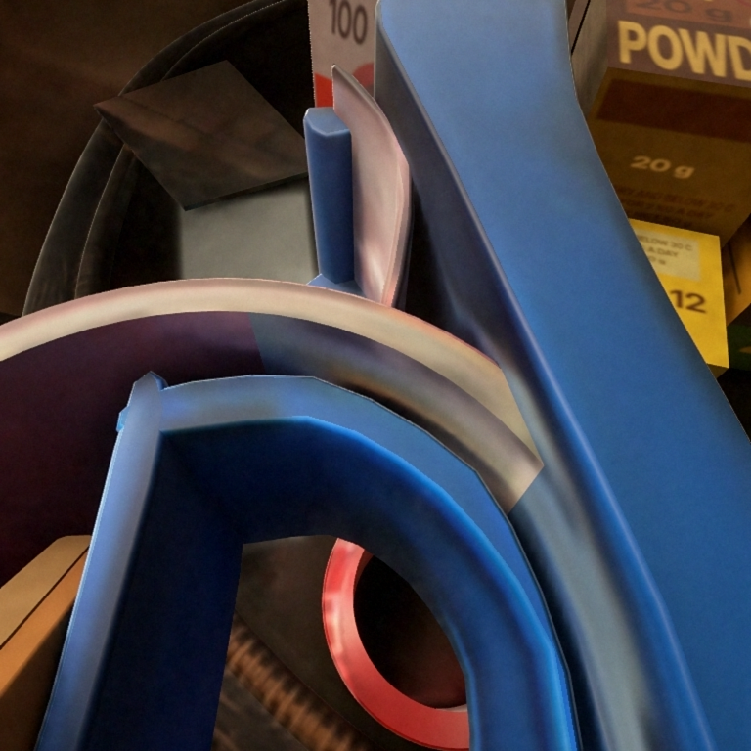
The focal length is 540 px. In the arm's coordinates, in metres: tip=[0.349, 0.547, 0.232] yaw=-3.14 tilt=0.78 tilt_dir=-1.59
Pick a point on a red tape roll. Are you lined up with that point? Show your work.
Red tape roll: at (344, 569)
Going straight down, the gripper lands at: (363, 657)
Error right in the picture ≈ -0.007 m
Error up in the picture ≈ 0.031 m
Picture right, in the arm's axes = (cos(yaw), sin(yaw)) = (cos(-3.14), sin(-3.14)) = (-1.000, -0.002)
Picture up, in the arm's axes = (-sin(yaw), cos(yaw)) = (0.002, -1.000)
Move = error right × picture right + error up × picture up = -0.007 × (-1.000, -0.002) + 0.031 × (0.002, -1.000) = (0.007, -0.031) m
Target = tip + move = (0.349, 0.547) + (0.007, -0.031) = (0.356, 0.516) m
Distance to move = √(0.007² + (-0.031)²) = 0.032 m
Lined up (within 0.02 m)? 0.032 ≥ 0.02, so no
